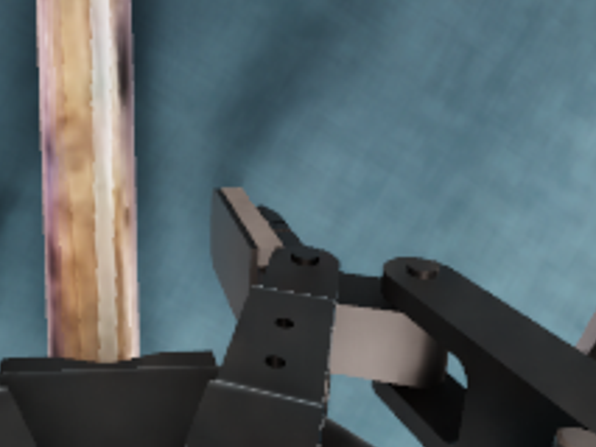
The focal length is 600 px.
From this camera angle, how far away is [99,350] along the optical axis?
0.145m

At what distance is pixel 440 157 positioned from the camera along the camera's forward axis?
207mm

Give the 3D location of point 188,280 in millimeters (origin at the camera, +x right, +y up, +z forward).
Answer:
(-34, -16, 178)

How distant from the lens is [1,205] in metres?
0.149

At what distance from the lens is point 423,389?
122mm

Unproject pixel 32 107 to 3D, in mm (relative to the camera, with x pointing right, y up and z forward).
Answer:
(-72, 31, 148)

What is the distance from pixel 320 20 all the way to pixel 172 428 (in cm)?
13.7

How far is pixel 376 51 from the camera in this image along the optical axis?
191mm

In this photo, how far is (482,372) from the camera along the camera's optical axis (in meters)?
0.100

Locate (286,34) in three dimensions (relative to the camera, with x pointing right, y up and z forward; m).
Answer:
(-0.005, 0.055, 0.178)

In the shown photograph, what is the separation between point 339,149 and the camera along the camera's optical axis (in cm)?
19.2

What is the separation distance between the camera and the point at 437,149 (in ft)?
0.676

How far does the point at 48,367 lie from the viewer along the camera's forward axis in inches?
3.25
